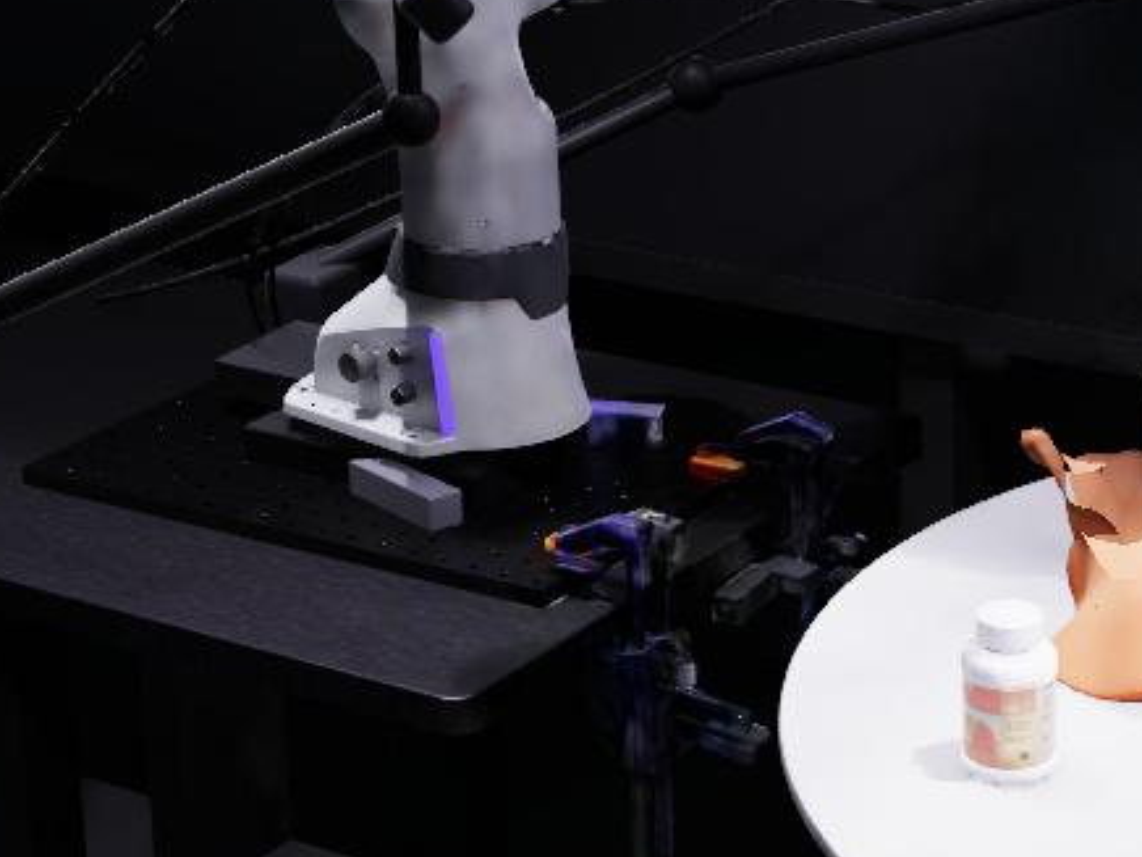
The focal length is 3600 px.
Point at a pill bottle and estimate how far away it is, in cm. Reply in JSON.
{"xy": [996, 748], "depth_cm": 208.4}
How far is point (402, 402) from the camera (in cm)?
251.6
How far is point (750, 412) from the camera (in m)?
2.710
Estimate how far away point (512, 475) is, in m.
2.529
